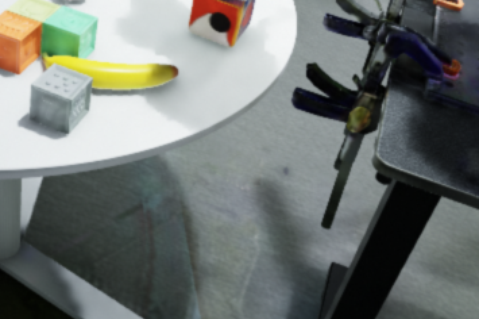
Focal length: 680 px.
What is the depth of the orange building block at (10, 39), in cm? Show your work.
Actual span: about 7.5 cm
Edge pixels: (2, 68), (19, 14)
Apparent span = sqrt((19 - 2)^2 + (68 - 14)^2) = 57 px
Distance = focal length * actual span / apparent span = 680 * 7.5 / 57 = 89.5 cm
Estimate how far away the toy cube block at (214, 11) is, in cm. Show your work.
Actual span: about 9.7 cm
Edge pixels: (191, 7), (250, 18)
Apparent span = sqrt((250 - 191)^2 + (18 - 7)^2) = 60 px
Distance = focal length * actual span / apparent span = 680 * 9.7 / 60 = 109.9 cm
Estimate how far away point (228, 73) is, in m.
1.00
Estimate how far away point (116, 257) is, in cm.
160.9
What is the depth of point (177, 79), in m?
0.96
